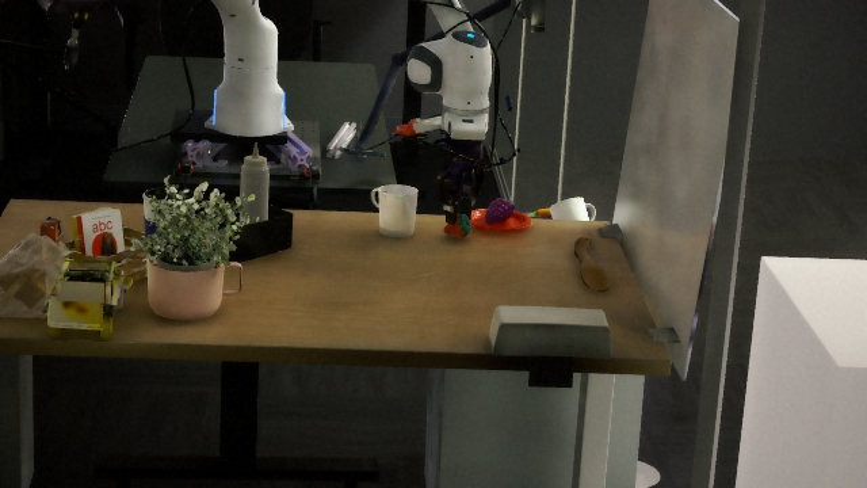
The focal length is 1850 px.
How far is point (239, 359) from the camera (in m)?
2.914
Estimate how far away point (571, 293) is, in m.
3.227
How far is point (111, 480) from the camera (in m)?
4.136
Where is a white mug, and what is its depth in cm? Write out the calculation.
Position in the image: (403, 214)
Endpoints: (379, 210), (415, 210)
Span in the image = 415 - 379 = 36 px
Physical span ≈ 6.9 cm
Depth = focal length * physical span / span in the image = 1850 * 6.9 / 36 = 354.6 cm
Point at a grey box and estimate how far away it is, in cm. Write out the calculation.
Position in the image: (524, 338)
Endpoints: (492, 347), (611, 347)
Span in the image = 611 - 492 = 119 px
Physical span ≈ 19.0 cm
Depth = focal length * physical span / span in the image = 1850 * 19.0 / 119 = 295.4 cm
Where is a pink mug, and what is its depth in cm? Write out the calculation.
Position in the image: (198, 286)
Endpoints: (147, 287), (221, 292)
Span in the image = sqrt((221 - 147)^2 + (292 - 287)^2) = 74 px
Physical span ≈ 11.9 cm
Depth = focal length * physical span / span in the image = 1850 * 11.9 / 74 = 297.5 cm
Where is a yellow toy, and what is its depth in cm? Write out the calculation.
Position in the image: (98, 286)
Endpoints: (54, 286), (114, 312)
Span in the image = sqrt((114 - 54)^2 + (312 - 286)^2) = 65 px
Physical span ≈ 10.2 cm
Depth = focal length * physical span / span in the image = 1850 * 10.2 / 65 = 290.3 cm
